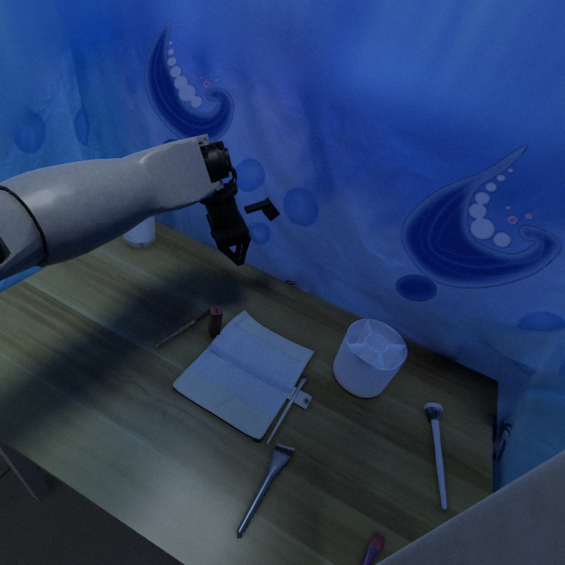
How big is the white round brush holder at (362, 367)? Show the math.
Actual size ≈ 15.9 cm
Opposite edges: (343, 389), (390, 326)
Apparent size = sqrt((390 - 343)^2 + (389 - 326)^2) = 79 px
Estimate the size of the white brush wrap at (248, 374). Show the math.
Actual size ≈ 19.4 cm
Opposite edges: (206, 348), (289, 399)
Apparent size = sqrt((289 - 206)^2 + (399 - 348)^2) = 97 px
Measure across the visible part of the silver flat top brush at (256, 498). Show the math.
Actual size ≈ 14.6 cm
Opposite edges: (237, 534), (285, 446)
Apparent size = sqrt((285 - 237)^2 + (534 - 446)^2) = 100 px
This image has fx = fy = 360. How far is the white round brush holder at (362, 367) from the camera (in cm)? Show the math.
Distance = focal length * actual size / apparent size = 360 * 15.9 / 79 = 72.5 cm
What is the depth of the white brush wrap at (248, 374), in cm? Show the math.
Distance = focal length * actual size / apparent size = 360 * 19.4 / 97 = 72.0 cm
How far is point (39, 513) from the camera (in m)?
1.081
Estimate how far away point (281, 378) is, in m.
0.718
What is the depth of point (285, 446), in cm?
61.8
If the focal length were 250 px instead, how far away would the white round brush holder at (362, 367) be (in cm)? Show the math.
Distance = focal length * actual size / apparent size = 250 * 15.9 / 79 = 50.3 cm
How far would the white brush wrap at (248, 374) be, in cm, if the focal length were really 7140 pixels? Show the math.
Distance = focal length * actual size / apparent size = 7140 * 19.4 / 97 = 1428.0 cm
